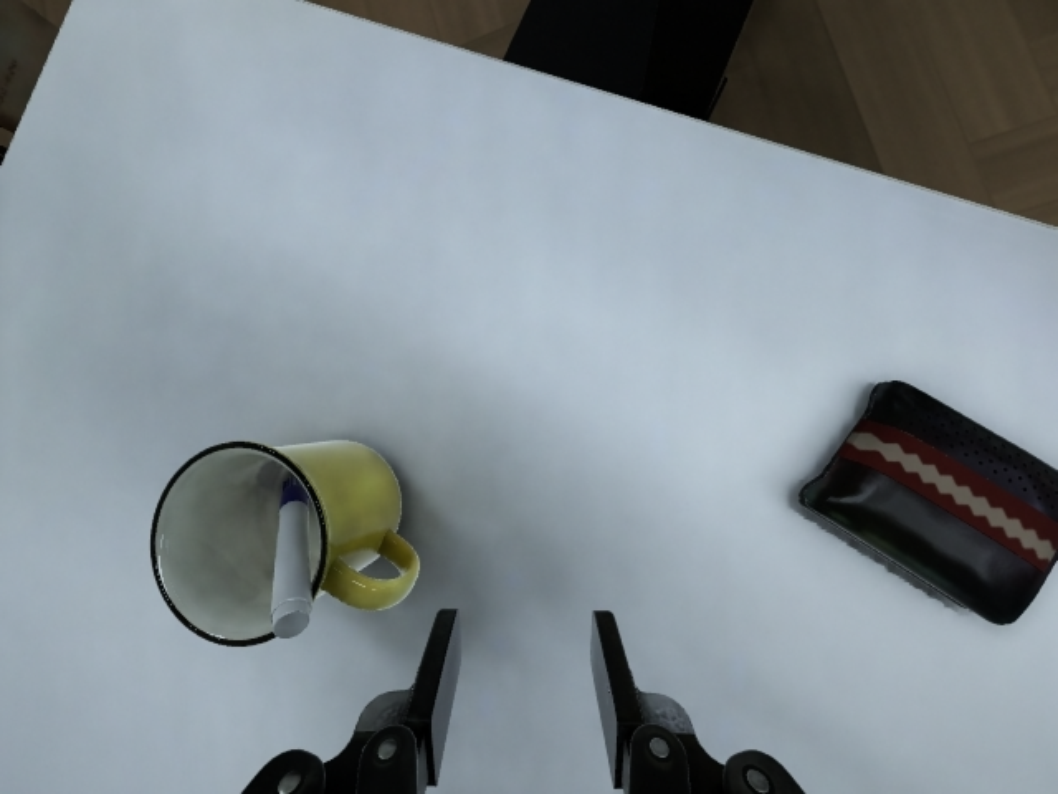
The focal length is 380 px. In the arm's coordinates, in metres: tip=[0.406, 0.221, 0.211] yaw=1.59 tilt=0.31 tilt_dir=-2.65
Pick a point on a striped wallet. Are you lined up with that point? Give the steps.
Striped wallet: pixel (906, 449)
Spot straight below the gripper: (552, 529)
Gap right in the picture ≈ 0.186 m
Gap up in the picture ≈ 0.056 m
Picture right, in the arm's axes = (cos(yaw), sin(yaw)) = (cos(1.59), sin(1.59)) = (-0.019, 1.000)
Picture up, in the arm's axes = (-sin(yaw), cos(yaw)) = (-1.000, -0.019)
Move = gap right × picture right + gap up × picture up = 0.186 × (-0.019, 1.000) + 0.056 × (-1.000, -0.019) = (-0.060, 0.185) m
New position = tip + move = (0.406, 0.221) + (-0.060, 0.185) = (0.346, 0.406) m
Distance to move = √((-0.060)² + 0.185²) = 0.194 m
Lined up (within 0.02 m)? 0.194 ≥ 0.02, so no
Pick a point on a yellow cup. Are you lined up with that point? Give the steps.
Yellow cup: pixel (192, 540)
Spot straight below the gripper: (552, 529)
Gap right in the picture ≈ -0.186 m
Gap up in the picture ≈ 0.009 m (measured in the arm's xy plane; from this camera angle, the point appears below the landing spot)
Picture right, in the arm's axes = (cos(yaw), sin(yaw)) = (cos(1.59), sin(1.59)) = (-0.019, 1.000)
Picture up, in the arm's axes = (-sin(yaw), cos(yaw)) = (-1.000, -0.019)
Move = gap right × picture right + gap up × picture up = -0.186 × (-0.019, 1.000) + 0.009 × (-1.000, -0.019) = (-0.005, -0.186) m
New position = tip + move = (0.406, 0.221) + (-0.005, -0.186) = (0.401, 0.035) m
Distance to move = √((-0.005)² + (-0.186)²) = 0.186 m
Lined up (within 0.02 m)? 0.186 ≥ 0.02, so no
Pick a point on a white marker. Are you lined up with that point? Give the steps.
White marker: pixel (295, 589)
Spot straight below the gripper: (552, 529)
Gap right in the picture ≈ -0.101 m
Gap up in the picture ≈ 0.000 m
Picture right, in the arm's axes = (cos(yaw), sin(yaw)) = (cos(1.59), sin(1.59)) = (-0.019, 1.000)
Picture up, in the arm's axes = (-sin(yaw), cos(yaw)) = (-1.000, -0.019)
Move = gap right × picture right + gap up × picture up = -0.101 × (-0.019, 1.000) + 0.000 × (-1.000, -0.019) = (0.002, -0.101) m
New position = tip + move = (0.406, 0.221) + (0.002, -0.101) = (0.408, 0.120) m
Distance to move = √(0.002² + (-0.101)²) = 0.101 m
Lined up (within 0.02 m)? 0.101 ≥ 0.02, so no
